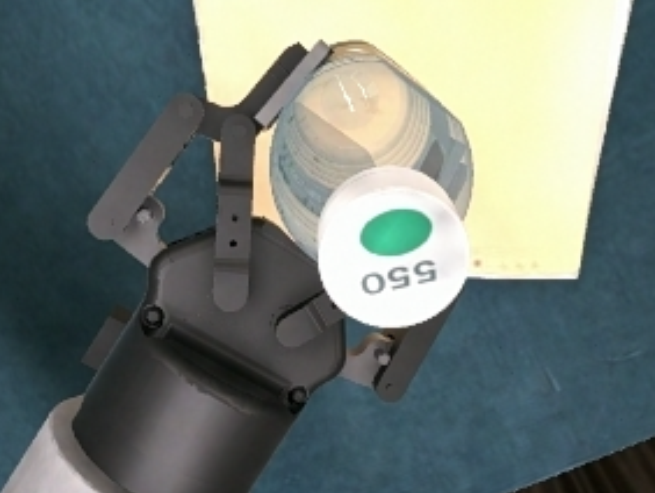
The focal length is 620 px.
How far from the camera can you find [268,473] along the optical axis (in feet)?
1.445

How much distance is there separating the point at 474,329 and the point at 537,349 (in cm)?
4.5

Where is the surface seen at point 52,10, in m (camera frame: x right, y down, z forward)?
(-0.140, -0.119, 0.325)

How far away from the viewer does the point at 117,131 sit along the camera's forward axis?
0.348 metres

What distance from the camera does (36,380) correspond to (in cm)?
41.1

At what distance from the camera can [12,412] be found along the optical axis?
42.2 cm

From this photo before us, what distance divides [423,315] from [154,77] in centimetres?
25.6

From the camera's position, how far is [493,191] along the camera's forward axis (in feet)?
1.159

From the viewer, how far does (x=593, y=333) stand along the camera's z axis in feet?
1.294

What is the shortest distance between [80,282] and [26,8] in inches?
6.08

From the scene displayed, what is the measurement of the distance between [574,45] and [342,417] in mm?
269

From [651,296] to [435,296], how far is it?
0.312 meters

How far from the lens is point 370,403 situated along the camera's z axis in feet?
1.367

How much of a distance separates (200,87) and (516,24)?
0.168 m

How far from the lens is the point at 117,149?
0.352m

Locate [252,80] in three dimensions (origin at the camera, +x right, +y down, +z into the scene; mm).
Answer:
(-39, -87, 332)

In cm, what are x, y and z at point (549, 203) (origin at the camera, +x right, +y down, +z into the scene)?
(12.8, -2.4, 35.6)

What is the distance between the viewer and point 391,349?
0.248 meters
